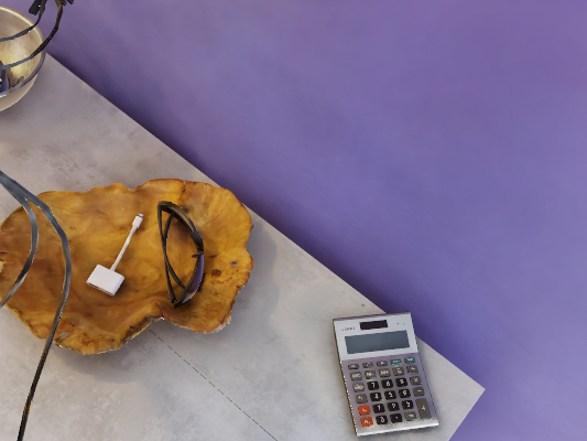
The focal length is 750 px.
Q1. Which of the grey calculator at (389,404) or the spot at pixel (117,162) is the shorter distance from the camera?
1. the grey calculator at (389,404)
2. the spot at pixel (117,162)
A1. 1.

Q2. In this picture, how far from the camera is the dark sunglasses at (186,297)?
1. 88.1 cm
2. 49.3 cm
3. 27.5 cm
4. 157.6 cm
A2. 1.

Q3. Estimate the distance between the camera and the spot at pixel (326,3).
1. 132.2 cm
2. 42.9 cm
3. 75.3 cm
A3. 3.

